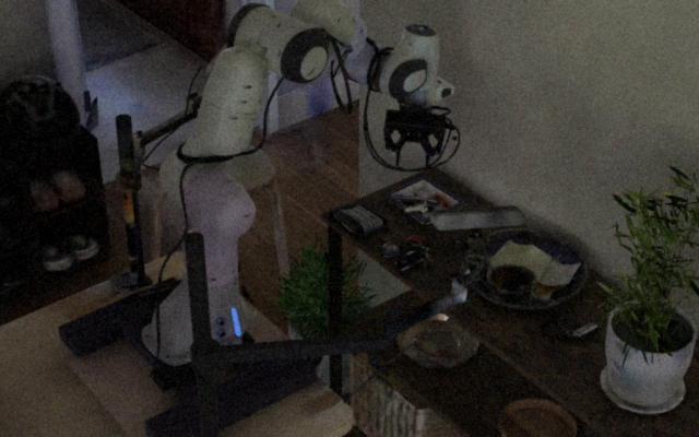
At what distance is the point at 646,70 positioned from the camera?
2.614 m

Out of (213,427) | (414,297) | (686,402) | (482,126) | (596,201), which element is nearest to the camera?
(213,427)

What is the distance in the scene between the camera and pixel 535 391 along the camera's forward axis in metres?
3.106

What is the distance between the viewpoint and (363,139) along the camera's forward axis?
3.555 m

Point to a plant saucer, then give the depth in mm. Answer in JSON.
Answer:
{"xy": [672, 403], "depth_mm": 2576}

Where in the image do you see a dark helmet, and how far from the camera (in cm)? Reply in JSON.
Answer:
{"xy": [24, 118], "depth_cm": 386.8}

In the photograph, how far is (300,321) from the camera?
357.2cm

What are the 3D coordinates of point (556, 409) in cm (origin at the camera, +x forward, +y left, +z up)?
(303.2, -48.3, -44.4)

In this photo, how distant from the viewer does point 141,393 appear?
2658 millimetres

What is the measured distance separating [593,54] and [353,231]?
27.95 inches

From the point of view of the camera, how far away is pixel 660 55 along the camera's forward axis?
2.568 metres

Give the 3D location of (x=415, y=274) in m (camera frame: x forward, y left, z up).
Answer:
(2.934, -0.149, -0.127)

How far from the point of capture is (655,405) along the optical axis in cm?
257.1

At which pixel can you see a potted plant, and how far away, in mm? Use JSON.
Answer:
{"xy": [665, 355], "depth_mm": 2461}

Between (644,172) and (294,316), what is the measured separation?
4.006ft

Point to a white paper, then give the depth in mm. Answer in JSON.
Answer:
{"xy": [556, 276], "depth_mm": 2888}

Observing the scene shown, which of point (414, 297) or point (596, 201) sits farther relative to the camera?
point (414, 297)

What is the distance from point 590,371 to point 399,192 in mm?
733

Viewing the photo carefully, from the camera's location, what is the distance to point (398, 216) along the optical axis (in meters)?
3.122

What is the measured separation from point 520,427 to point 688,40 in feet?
3.265

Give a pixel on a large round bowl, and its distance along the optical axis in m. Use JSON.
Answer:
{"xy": [496, 280], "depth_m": 2.896}

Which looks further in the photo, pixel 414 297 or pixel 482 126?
pixel 414 297
